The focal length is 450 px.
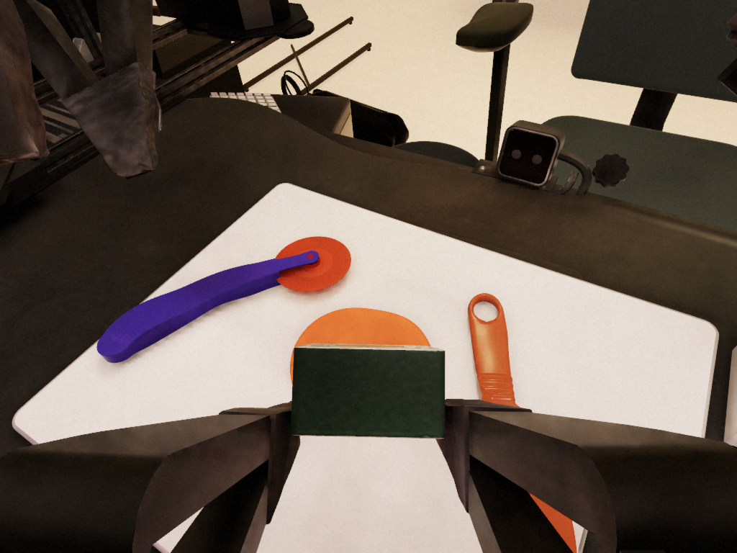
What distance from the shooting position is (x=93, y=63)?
0.633 metres

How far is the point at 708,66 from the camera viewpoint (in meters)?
1.025

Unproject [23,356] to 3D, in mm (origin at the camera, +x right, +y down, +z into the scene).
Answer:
(-242, 56, 318)

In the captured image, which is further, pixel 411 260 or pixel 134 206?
pixel 134 206

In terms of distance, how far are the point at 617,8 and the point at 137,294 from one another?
1.203 metres

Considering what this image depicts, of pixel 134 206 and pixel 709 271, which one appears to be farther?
pixel 134 206

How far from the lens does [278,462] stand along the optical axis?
0.105m

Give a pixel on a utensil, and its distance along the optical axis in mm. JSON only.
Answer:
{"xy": [296, 271], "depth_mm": 339}

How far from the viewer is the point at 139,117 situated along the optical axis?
0.438ft

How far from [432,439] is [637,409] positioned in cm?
11.8

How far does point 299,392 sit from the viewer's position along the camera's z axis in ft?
0.347

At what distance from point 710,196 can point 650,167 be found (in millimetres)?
127

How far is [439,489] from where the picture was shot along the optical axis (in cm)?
23.6

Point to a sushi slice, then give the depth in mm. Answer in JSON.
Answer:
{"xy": [407, 406], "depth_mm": 105}

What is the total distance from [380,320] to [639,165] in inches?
35.97

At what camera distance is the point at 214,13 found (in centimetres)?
67.4

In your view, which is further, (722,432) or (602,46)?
(602,46)

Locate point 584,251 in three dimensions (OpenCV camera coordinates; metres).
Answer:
(0.167, -0.019, 0.352)

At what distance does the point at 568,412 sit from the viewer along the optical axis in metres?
0.260

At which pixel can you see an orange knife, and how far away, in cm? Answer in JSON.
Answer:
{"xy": [497, 382], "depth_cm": 26.9}
